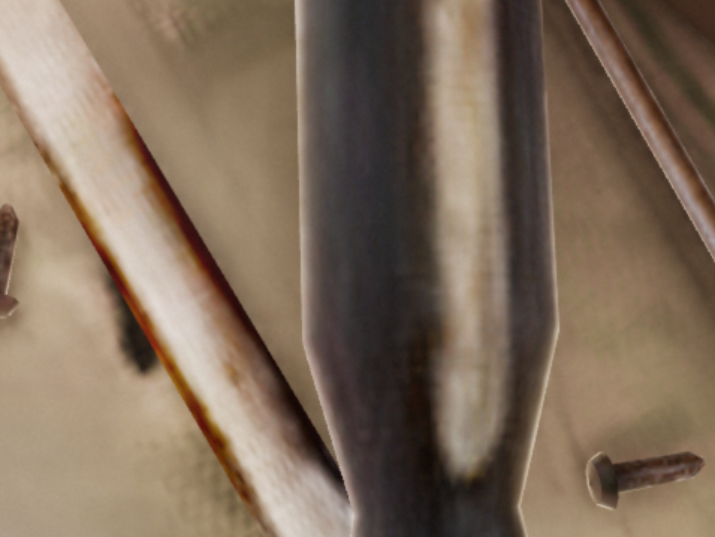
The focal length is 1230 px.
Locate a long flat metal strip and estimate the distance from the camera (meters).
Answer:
(192, 283), 0.160 meters

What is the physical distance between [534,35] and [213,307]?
0.229 ft

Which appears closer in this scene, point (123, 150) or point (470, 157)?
point (470, 157)

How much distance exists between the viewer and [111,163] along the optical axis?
0.164 metres

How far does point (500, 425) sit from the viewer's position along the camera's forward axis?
9.6cm

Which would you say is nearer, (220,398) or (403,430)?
(403,430)

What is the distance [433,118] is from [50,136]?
0.270 feet

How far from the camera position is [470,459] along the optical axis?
95mm

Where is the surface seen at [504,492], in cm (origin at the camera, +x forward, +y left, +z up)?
(9.7, -1.2, -1.8)

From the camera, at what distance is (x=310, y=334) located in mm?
101

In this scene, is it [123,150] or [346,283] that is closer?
[346,283]

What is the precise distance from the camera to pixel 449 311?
0.094m

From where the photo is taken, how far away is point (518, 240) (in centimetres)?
9.8

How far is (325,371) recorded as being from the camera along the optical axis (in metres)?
0.099

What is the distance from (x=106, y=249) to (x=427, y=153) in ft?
0.248

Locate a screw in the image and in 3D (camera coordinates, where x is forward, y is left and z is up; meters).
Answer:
(612, 477), at (0.149, -0.031, -0.026)

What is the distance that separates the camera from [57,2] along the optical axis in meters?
0.169

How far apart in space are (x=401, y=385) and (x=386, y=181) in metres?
0.016

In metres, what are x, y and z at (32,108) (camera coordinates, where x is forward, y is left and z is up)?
(0.166, 0.043, 0.021)
